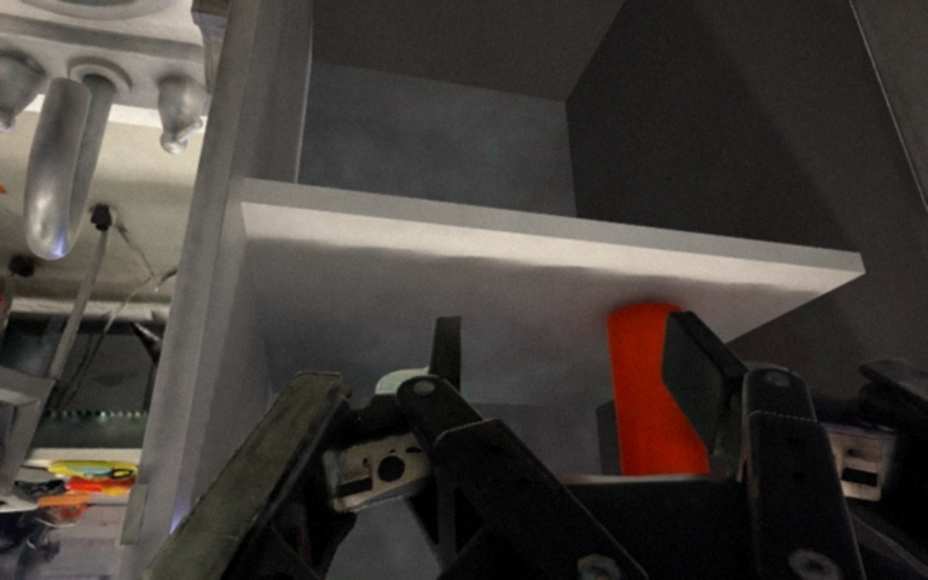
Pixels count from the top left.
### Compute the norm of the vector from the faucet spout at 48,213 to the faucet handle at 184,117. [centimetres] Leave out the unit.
13.3

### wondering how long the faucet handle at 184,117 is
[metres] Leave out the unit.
0.053

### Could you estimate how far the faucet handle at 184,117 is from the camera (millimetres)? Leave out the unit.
410

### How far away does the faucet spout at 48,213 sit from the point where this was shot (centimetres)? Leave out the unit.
30.4

